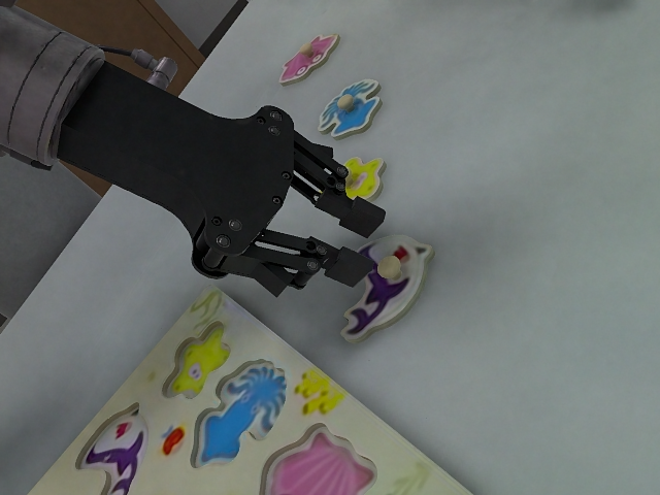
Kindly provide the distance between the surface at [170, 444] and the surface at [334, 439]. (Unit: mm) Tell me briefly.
About 105mm, straight-line.

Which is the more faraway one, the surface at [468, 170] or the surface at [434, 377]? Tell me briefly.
The farther one is the surface at [468, 170].

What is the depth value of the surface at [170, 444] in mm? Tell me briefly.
I'd say 347mm.

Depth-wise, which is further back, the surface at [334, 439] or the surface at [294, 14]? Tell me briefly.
The surface at [294, 14] is more distant.

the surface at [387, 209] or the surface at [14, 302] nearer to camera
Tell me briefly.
The surface at [387, 209] is closer.

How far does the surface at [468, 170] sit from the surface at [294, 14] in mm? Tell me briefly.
About 391mm, straight-line.

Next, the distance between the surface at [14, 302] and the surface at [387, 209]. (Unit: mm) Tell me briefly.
Roughly 475mm in a straight line.

